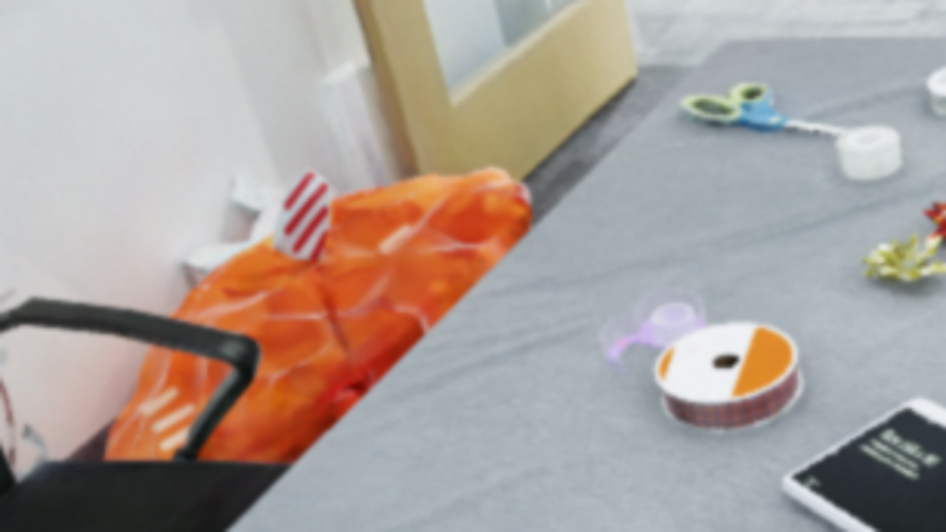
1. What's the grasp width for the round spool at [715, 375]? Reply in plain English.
In reality, the round spool at [715, 375] is 0.093 metres wide.
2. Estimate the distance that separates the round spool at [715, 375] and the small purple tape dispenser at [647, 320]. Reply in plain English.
distance from the round spool at [715, 375] to the small purple tape dispenser at [647, 320] is roughly 0.142 metres
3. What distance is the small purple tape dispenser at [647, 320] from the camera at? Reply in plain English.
The camera is separated from the small purple tape dispenser at [647, 320] by 1.111 metres.
